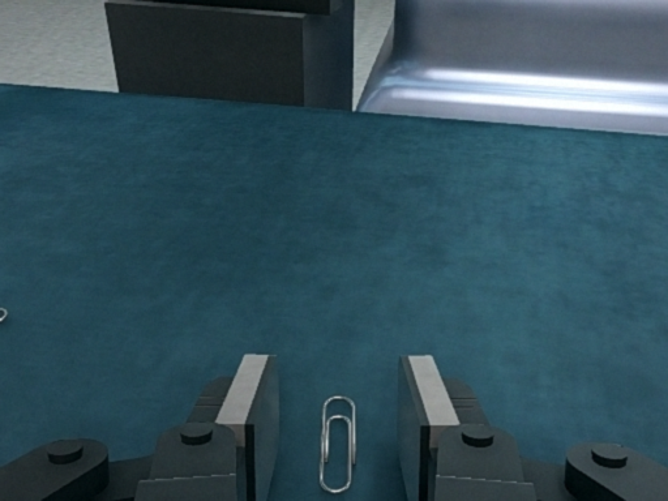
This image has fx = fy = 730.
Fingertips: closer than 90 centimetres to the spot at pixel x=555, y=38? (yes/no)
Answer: yes
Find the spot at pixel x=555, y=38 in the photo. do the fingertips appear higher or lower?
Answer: lower
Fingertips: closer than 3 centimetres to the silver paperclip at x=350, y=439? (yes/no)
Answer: yes
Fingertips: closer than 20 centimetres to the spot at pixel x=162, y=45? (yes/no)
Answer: no
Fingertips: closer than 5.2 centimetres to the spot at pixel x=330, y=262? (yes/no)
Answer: no
